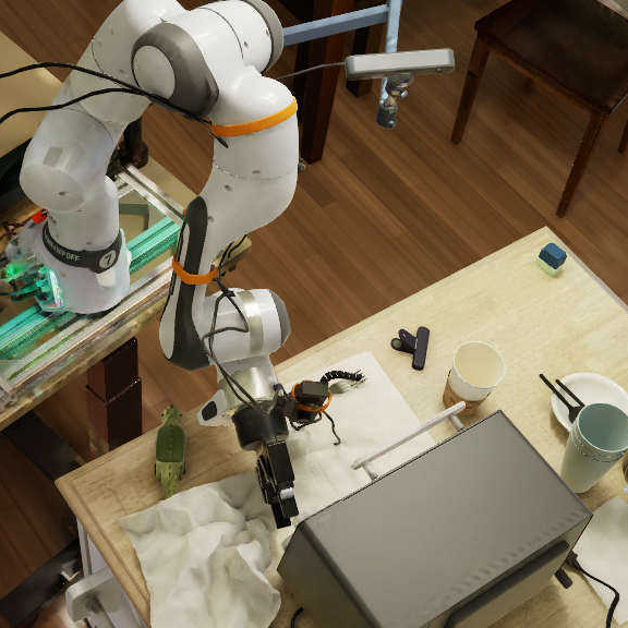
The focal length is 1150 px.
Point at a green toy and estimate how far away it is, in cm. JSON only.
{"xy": [168, 463], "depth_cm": 170.5}
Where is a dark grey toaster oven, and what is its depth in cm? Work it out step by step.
Location: (448, 559)
Endpoints: (305, 610), (555, 471)
Apparent size = sqrt((555 - 305)**2 + (610 - 471)**2) = 286 px
Real size ~ 39.7 cm
Distance = focal length * real size / apparent size = 1150 * 39.7 / 286 = 159.6 cm
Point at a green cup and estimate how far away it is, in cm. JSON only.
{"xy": [582, 469], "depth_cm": 175.5}
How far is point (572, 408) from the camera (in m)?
1.898
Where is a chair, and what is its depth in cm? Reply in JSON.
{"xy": [575, 70], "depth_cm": 318.8}
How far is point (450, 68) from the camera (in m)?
1.784
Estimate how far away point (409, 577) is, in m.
1.476
